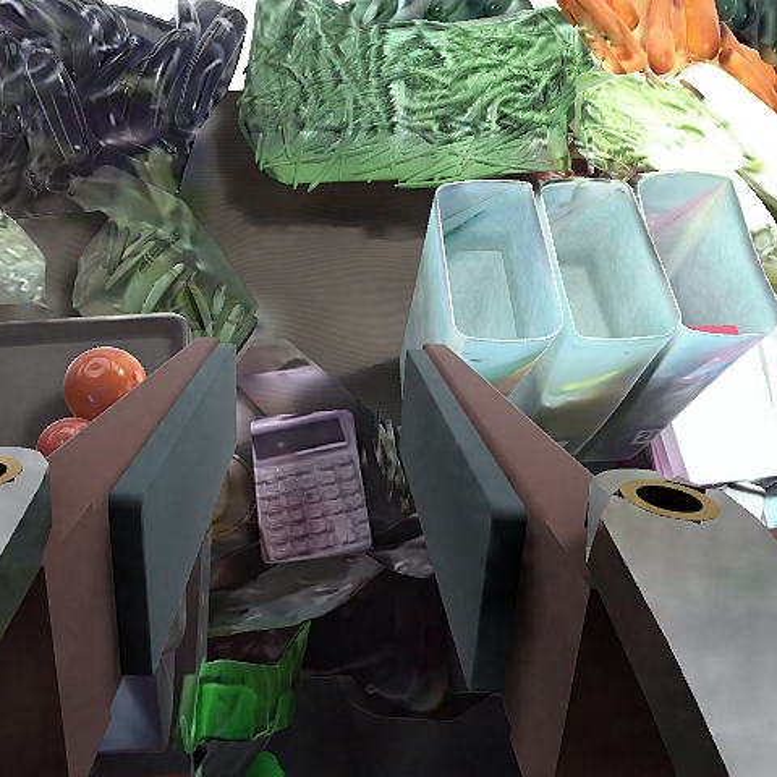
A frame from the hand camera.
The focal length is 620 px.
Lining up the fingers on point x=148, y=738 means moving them 12.2 cm left and 33.7 cm down.
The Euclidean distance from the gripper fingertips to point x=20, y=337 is 38.0 cm.
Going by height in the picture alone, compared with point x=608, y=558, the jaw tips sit higher.
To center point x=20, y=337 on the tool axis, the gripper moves 21.2 cm left and 6.0 cm down.
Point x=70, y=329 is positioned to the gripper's left.
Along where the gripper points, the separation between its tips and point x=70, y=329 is 31.3 cm.
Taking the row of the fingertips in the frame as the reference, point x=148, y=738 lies below it.
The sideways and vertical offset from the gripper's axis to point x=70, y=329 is 17.7 cm left and 5.4 cm down.
